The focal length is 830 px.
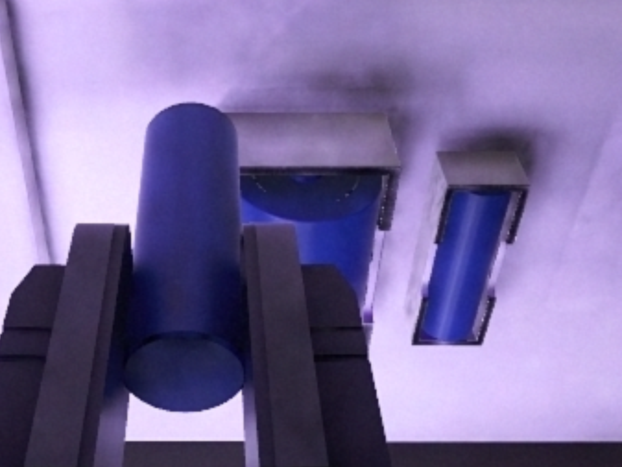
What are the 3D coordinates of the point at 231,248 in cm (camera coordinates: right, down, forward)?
(-1.1, 0.2, 11.5)

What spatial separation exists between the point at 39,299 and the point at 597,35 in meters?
0.135

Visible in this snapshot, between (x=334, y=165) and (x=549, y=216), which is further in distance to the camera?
(x=549, y=216)

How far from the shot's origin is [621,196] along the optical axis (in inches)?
8.48

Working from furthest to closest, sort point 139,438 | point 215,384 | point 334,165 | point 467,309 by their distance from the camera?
point 139,438 > point 467,309 > point 334,165 > point 215,384

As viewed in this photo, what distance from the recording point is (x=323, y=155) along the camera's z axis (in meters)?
0.177

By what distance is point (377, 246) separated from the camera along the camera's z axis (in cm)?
19.6

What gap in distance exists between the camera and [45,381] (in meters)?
0.086

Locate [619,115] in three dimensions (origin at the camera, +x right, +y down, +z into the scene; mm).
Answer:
(69, -27, 198)

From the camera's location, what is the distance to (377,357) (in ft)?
0.821

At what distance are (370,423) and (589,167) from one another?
0.447 ft

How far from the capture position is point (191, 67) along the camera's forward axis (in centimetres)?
17.8

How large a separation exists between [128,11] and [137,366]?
0.091 metres

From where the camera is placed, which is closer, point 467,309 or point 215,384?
point 215,384

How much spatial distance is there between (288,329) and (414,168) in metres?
0.116

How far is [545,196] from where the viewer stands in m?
0.213

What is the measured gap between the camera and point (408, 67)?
18.4cm

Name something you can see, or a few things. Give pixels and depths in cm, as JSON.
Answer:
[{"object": "thin blue rod", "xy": [458, 305], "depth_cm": 21.6}, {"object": "blue cylinder", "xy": [200, 301], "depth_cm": 10.4}]
